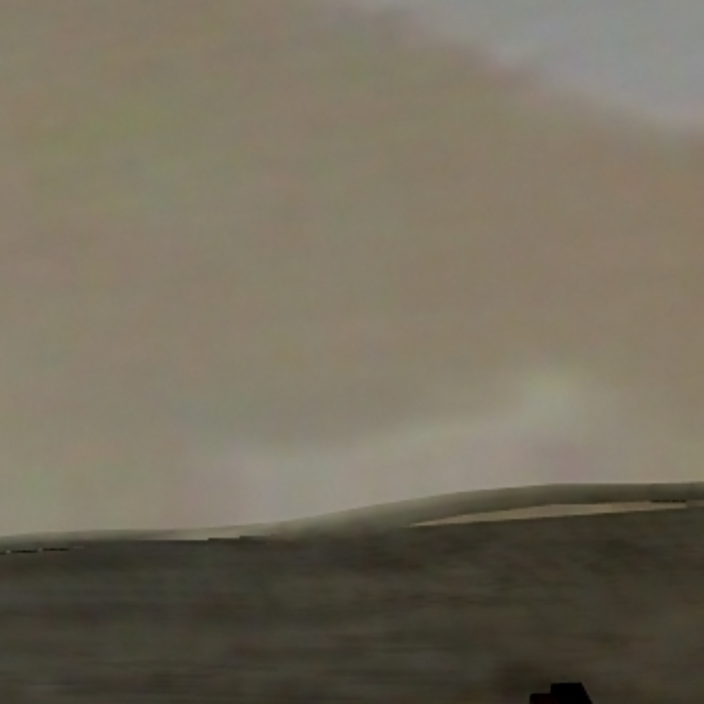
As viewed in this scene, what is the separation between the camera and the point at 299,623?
12.6 cm

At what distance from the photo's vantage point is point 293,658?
0.143m

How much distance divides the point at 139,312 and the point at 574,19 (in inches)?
1.89

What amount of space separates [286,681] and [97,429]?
0.065 m

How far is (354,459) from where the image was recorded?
96 mm

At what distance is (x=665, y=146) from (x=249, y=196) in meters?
0.036

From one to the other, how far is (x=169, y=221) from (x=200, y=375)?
0.016 metres

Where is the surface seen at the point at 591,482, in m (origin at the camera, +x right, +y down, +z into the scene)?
(0.018, 0.010, 0.093)

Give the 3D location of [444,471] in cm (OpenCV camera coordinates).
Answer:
(0.7, 0.9, 9.4)

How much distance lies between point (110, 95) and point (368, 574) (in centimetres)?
5.2

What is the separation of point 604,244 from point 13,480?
2.08 inches

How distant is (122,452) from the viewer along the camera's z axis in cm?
9.9

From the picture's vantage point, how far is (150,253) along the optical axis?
0.107m

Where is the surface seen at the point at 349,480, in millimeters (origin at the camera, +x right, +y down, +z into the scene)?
(0, 10, 95)

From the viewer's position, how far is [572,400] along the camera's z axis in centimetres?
9.5

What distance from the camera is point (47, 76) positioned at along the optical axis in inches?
4.63

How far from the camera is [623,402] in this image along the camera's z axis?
0.310 ft

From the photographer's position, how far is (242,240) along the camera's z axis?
4.17 inches
